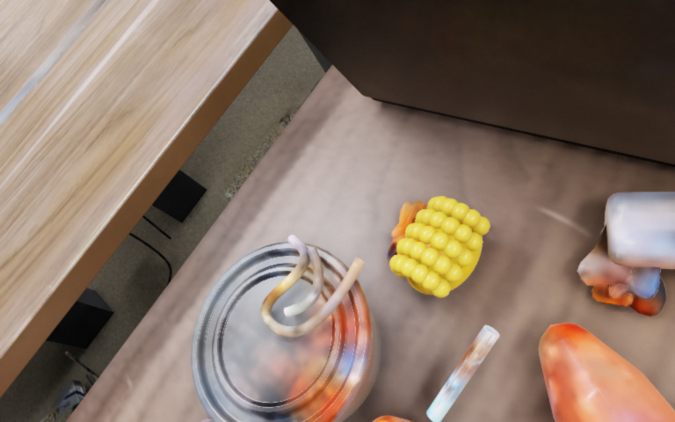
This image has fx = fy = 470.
farther one between the toy corn at (434,269) and the point at (565,359) = toy corn at (434,269)
distance from the round tub at (306,310) to the toy corn at (434,269) (meters) = 0.09
measured distance the point at (574,107) to the point at (331,379) (meters) = 0.22
